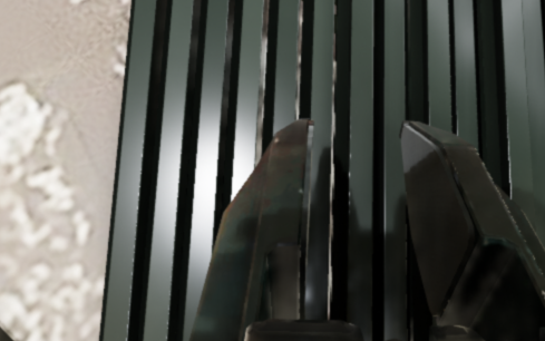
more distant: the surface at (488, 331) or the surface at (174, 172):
The surface at (174, 172)
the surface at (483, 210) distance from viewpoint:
5.9cm
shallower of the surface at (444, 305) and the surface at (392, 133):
The surface at (444, 305)
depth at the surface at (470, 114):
12.9cm
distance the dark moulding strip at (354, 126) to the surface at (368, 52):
2.7cm
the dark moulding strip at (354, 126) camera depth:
12.3cm
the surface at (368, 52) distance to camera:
12.6cm
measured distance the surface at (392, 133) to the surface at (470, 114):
3.0cm
